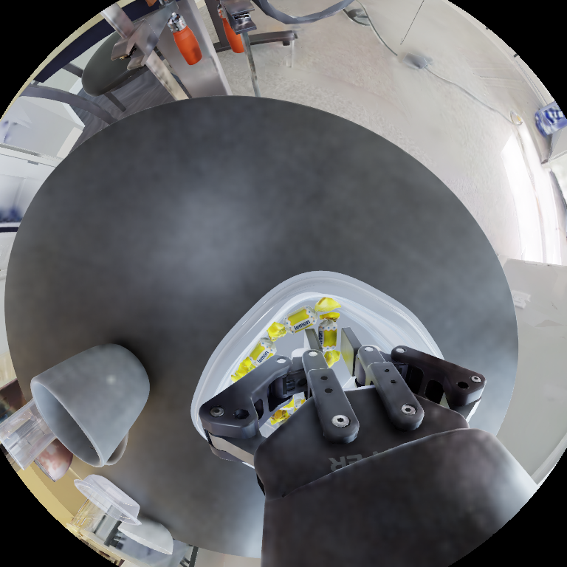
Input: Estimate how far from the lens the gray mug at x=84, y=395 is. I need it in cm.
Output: 10.2 cm
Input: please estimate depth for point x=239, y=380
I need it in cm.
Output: 9.5 cm
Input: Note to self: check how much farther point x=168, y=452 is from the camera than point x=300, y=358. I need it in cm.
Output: 8.8 cm
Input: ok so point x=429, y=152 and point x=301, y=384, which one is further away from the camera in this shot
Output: point x=429, y=152
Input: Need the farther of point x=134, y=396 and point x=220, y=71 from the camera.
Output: point x=220, y=71
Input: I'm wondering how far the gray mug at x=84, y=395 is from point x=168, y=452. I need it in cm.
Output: 18.3 cm
